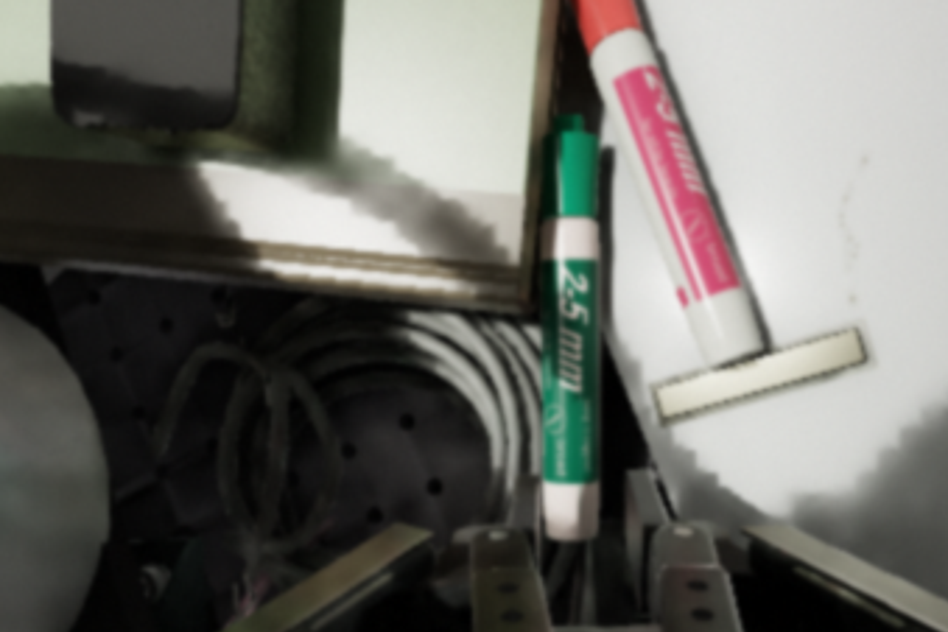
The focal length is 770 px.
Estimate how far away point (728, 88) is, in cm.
21.3
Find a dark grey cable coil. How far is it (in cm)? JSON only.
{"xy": [314, 322], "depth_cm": 27.5}
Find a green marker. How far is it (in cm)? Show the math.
Position in the image: (563, 501)
Edge pixels: (569, 216), (569, 542)
Size in the image = 542 - 216 = 326 px
True size ≈ 9.4 cm
Depth = focal length * true size / size in the image = 770 * 9.4 / 326 = 22.2 cm
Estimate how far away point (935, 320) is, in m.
0.197
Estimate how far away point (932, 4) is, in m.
0.191
